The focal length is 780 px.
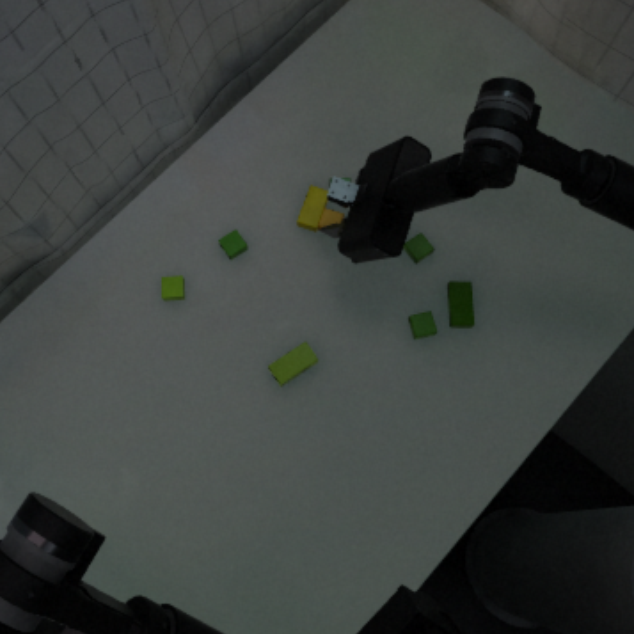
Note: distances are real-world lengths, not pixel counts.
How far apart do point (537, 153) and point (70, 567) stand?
1.876 feet

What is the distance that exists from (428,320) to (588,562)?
0.333 metres

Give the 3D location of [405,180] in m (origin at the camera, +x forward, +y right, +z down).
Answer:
(0.862, 0.098, -0.154)

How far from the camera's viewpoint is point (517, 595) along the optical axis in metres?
1.338

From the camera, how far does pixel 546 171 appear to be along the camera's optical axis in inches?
32.33

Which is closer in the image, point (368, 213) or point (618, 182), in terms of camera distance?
point (618, 182)

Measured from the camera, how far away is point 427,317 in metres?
1.012

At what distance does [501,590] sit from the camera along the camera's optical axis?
4.724 feet

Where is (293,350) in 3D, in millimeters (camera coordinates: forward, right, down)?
(997, -30, 39)

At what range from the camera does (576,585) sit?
1.030m

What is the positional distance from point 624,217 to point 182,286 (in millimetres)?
533

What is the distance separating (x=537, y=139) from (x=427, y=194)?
0.409 feet

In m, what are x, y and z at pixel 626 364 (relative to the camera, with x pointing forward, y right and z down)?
(1.779, 0.667, 0.094)

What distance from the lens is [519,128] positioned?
0.766m

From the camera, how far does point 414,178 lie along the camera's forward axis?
84.8cm

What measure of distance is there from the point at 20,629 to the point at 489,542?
113.6cm

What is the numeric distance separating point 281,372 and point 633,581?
0.433 meters

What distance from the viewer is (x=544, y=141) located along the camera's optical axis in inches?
30.94

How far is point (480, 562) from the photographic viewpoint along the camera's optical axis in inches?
61.87
